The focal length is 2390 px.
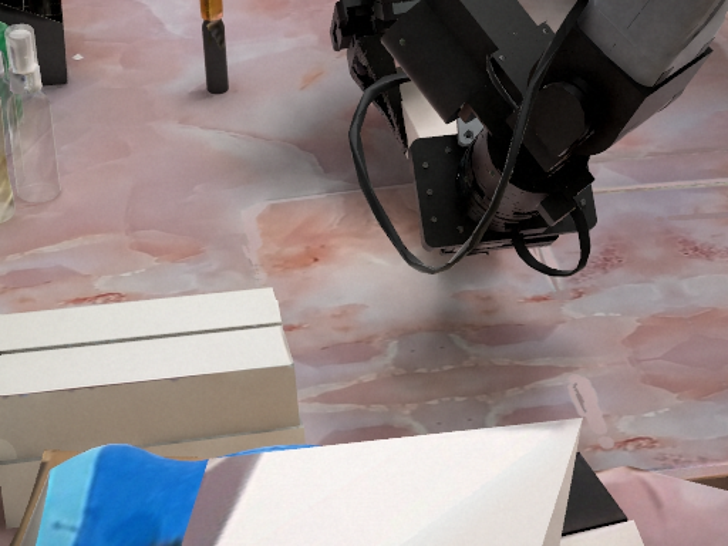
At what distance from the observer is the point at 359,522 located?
0.770m

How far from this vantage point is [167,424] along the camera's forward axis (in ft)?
4.157

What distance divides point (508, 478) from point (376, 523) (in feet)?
0.162

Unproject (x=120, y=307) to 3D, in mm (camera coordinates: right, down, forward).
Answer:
(-134, 19, 1318)

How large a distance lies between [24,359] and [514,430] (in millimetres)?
517

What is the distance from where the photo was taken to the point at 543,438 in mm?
808

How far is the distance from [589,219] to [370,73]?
258 mm

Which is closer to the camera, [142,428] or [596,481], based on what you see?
[596,481]

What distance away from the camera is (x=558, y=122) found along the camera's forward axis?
47.86 inches

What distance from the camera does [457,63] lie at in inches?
50.23

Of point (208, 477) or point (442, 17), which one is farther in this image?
point (442, 17)

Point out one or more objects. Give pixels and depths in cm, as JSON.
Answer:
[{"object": "small clear spray bottle", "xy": [37, 186], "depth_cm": 159.5}, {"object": "white box", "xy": [212, 306], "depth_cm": 131.6}, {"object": "roll-on bottle", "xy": [211, 47], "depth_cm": 171.9}]

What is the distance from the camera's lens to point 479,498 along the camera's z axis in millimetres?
779

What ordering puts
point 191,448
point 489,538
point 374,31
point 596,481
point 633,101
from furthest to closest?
1. point 374,31
2. point 191,448
3. point 633,101
4. point 596,481
5. point 489,538

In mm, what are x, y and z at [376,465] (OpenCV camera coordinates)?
(4, 64, 798)

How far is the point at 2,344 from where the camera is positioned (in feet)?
4.221

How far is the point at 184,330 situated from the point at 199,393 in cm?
4.8

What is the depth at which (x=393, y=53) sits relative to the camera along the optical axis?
4.259 feet
